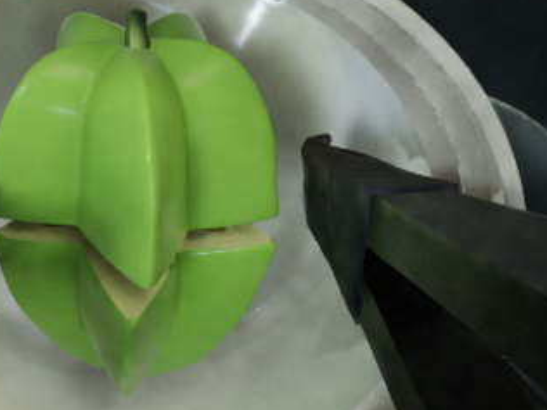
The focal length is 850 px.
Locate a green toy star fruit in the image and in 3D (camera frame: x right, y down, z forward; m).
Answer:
(106,160), at (-0.025, -0.007, 0.127)

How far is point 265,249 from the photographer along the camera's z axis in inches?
5.83

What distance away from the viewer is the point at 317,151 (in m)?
0.143

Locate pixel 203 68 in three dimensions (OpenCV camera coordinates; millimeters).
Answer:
(-11, -22, 133)

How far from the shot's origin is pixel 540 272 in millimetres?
93

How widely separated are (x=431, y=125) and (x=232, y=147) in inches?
1.20

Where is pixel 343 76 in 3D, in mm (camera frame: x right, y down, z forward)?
(14, -26, 173)

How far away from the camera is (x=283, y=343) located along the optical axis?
0.189m

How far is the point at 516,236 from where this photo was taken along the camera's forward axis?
0.343 ft

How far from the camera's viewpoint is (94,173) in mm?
131

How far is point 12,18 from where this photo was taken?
15.3 centimetres

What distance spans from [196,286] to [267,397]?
0.040 meters

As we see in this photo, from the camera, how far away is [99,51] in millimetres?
131
